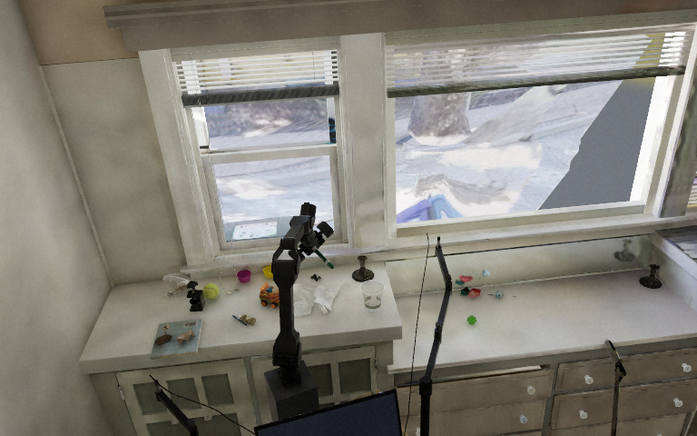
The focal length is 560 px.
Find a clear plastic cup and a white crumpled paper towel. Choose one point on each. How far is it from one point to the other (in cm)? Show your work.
Clear plastic cup: pixel (370, 298), depth ≈ 206.4 cm
White crumpled paper towel: pixel (299, 298), depth ≈ 220.9 cm
Difference across the image ≈ 27.5 cm
Depth difference = 220.9 - 206.4 = 14.5 cm
Total distance = sqrt(difference across the image^2 + depth difference^2) = sqrt(27.5^2 + 14.5^2) = 31.1 cm
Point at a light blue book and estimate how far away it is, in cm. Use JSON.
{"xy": [169, 349], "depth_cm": 198.3}
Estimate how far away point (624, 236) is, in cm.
253.1
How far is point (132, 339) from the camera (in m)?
2.064
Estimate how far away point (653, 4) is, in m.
2.029
